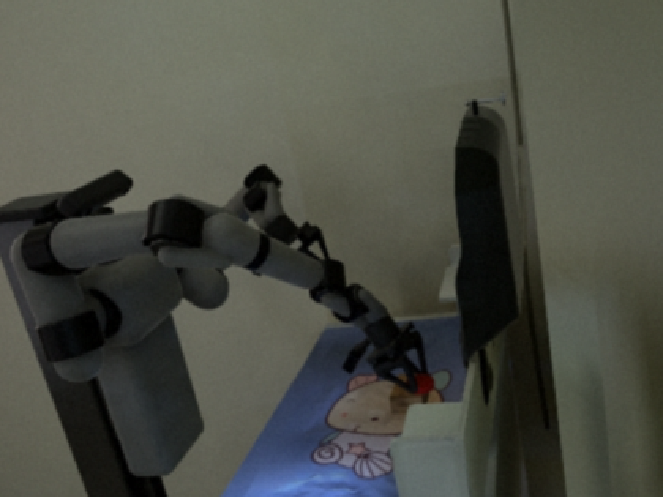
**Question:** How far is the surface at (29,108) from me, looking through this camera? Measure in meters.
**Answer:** around 1.98 m

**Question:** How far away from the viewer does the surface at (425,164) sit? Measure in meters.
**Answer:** around 1.75 m

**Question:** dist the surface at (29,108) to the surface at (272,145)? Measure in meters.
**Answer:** around 0.63 m

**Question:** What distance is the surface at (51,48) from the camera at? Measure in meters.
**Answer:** around 1.90 m

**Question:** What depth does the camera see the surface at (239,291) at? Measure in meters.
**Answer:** around 2.00 m

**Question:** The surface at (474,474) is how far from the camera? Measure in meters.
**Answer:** around 1.08 m

